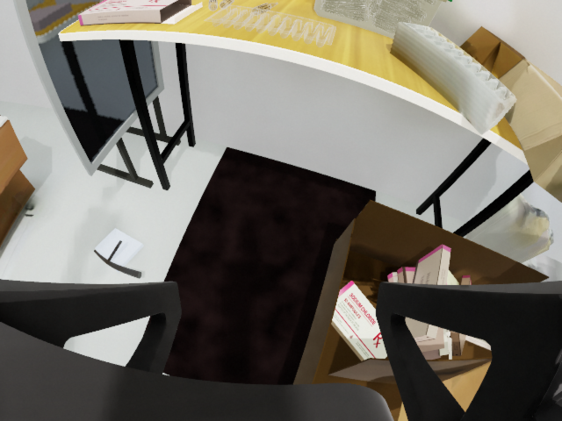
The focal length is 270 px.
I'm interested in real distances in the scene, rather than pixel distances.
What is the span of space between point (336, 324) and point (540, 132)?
1.868 ft

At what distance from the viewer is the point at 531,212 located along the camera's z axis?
2.265 feet

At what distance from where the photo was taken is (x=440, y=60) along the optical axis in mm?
318

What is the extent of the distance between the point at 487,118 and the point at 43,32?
32.44 inches

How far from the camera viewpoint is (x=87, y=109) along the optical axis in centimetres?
56.1

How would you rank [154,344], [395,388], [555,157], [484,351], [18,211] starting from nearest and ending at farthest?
[154,344], [555,157], [395,388], [484,351], [18,211]

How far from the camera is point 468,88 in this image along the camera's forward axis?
0.299 meters

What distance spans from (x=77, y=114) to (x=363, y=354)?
938 millimetres

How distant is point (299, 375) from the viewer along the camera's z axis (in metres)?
0.523

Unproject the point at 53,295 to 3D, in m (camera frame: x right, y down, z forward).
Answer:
(-0.041, 0.015, 0.035)

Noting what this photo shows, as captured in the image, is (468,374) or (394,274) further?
(394,274)

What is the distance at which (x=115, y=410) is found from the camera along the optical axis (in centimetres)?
1.3

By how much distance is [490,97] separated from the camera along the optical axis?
0.900 ft

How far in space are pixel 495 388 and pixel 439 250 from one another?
1.942ft

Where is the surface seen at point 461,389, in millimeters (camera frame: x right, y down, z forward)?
(329, 328, 339)

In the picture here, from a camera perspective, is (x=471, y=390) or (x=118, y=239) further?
(x=118, y=239)

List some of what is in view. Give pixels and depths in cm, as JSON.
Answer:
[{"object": "clear plastic vial tray", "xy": [288, 22], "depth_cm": 36.2}, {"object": "white plastic vial tray", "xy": [451, 76], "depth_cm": 31.5}]

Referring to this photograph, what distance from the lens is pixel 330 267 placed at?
2.200 ft
